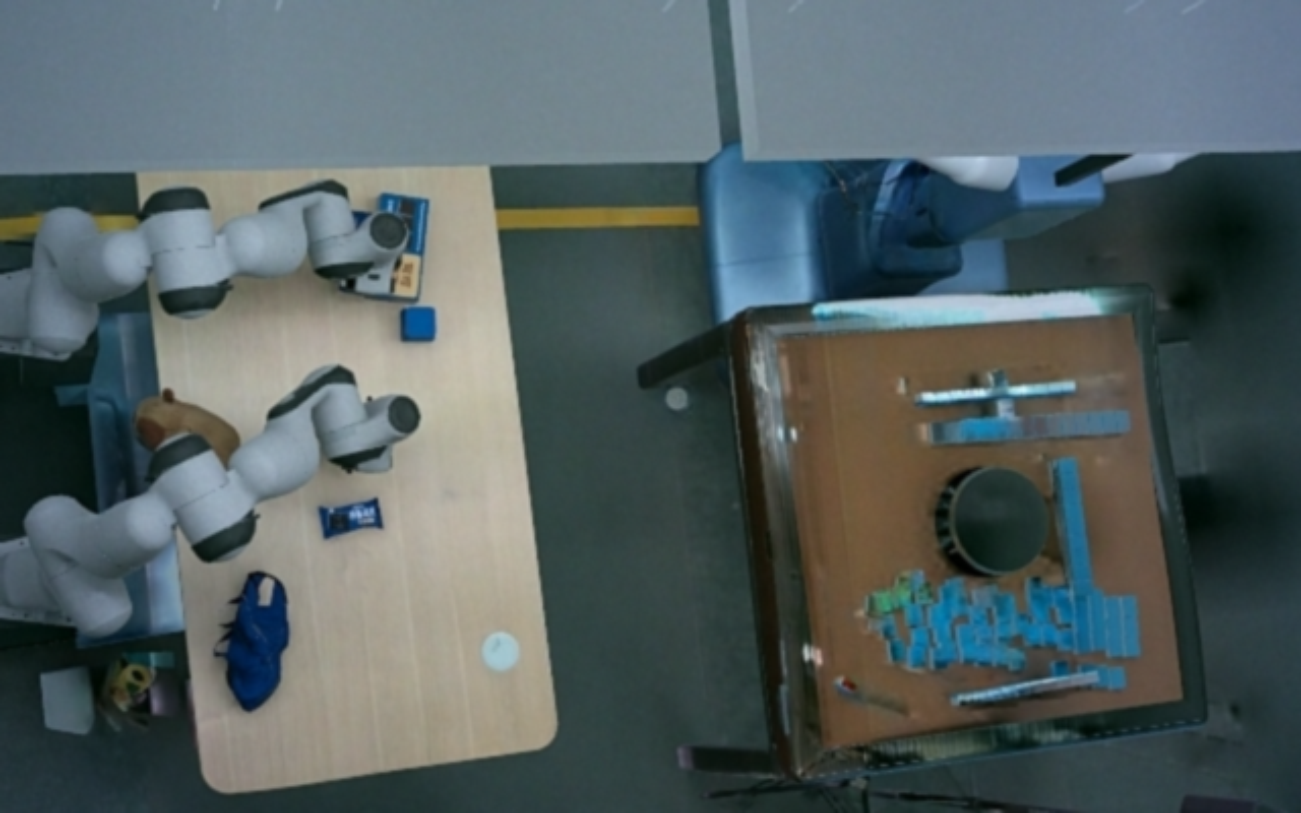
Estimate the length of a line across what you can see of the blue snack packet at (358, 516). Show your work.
True size ≈ 11.5 cm
Endpoints: (321, 523), (380, 512)
Size in the image = √((380 − 321)² + (523 − 512)²) = 60 px
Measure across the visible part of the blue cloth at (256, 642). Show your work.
True size ≈ 11.7 cm
Endpoints: (223, 635), (284, 648)
Size in the image = √((284 − 223)² + (648 − 635)²) = 62 px
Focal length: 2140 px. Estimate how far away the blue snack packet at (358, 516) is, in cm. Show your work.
Depth = focal length × true size ÷ size in the image = 2140 × 11.5 ÷ 60 = 410.2 cm
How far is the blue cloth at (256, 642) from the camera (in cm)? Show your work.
Depth = focal length × true size ÷ size in the image = 2140 × 11.7 ÷ 62 = 403.8 cm
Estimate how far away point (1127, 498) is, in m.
4.61
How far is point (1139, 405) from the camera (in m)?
4.64
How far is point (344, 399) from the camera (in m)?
3.79
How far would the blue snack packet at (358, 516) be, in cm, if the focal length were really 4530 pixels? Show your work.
Depth = focal length × true size ÷ size in the image = 4530 × 11.5 ÷ 60 = 868.2 cm
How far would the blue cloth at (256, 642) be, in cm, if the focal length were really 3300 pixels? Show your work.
Depth = focal length × true size ÷ size in the image = 3300 × 11.7 ÷ 62 = 622.7 cm
